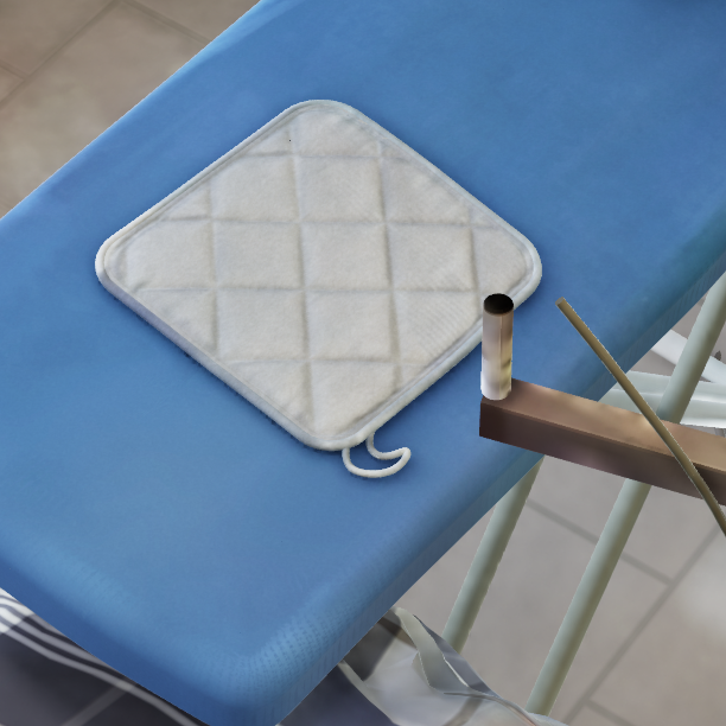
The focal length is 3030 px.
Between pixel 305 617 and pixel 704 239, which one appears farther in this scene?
pixel 704 239

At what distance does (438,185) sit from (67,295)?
0.245 metres

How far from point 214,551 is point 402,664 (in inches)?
9.06

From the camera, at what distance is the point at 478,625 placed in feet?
9.153

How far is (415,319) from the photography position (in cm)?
182.8

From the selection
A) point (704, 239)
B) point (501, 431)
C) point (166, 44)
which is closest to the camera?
point (501, 431)

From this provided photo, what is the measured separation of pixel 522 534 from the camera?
285.9 centimetres

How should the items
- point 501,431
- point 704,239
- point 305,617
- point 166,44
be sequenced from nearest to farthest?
point 501,431 → point 305,617 → point 704,239 → point 166,44

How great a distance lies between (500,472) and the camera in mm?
1795

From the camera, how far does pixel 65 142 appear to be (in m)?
3.159

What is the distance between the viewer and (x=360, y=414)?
1785 millimetres

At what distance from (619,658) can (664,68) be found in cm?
91.4

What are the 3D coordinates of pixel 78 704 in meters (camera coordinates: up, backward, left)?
(-0.205, -1.820, 0.171)

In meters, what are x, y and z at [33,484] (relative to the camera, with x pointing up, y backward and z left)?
(-0.070, -1.749, 0.190)

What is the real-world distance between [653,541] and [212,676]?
122.9 cm

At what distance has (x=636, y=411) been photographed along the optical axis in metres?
2.445

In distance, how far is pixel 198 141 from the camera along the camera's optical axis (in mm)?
1919

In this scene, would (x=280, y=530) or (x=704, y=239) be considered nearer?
(x=280, y=530)

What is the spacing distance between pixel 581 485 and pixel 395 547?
1.171 metres

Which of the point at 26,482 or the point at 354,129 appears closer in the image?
the point at 26,482

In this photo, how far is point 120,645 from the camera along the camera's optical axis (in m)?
1.707

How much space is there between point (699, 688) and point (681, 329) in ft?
1.411

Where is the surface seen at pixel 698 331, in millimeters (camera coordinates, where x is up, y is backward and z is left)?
(25, -2427, -268)
